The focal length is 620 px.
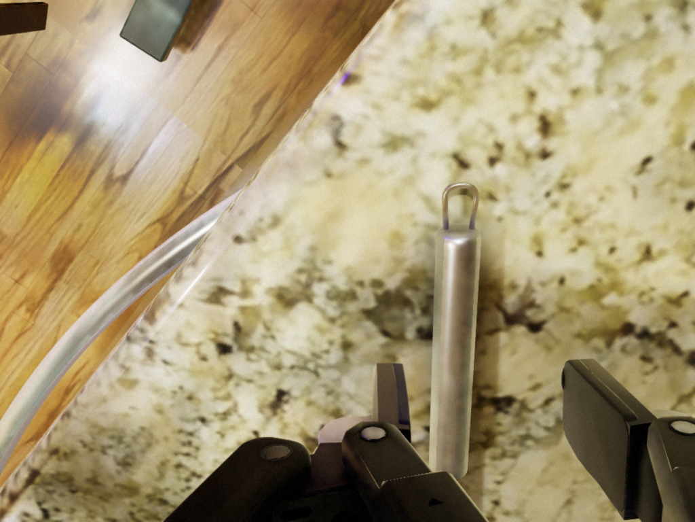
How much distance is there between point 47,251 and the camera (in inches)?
49.38

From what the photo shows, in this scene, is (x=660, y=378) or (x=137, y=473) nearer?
(x=660, y=378)

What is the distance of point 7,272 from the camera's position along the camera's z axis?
127.6 cm

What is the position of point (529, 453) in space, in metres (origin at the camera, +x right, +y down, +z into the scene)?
(0.088, 0.093, 0.303)

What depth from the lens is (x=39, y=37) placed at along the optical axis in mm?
1090

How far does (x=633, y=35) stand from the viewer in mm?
227

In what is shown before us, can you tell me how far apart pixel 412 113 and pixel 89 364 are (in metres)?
1.29

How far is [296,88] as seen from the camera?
1109 millimetres

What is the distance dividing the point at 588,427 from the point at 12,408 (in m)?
0.41

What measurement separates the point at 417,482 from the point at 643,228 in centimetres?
20.3

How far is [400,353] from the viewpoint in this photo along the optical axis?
28.3cm

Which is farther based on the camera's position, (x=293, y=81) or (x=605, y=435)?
(x=293, y=81)

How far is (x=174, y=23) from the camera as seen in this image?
1003 millimetres

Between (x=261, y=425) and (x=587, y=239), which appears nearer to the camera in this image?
(x=587, y=239)

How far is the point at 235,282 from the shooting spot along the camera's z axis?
272mm

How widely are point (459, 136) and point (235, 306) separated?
121 mm

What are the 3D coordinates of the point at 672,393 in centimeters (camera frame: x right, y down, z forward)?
(15.0, 6.1, 28.7)
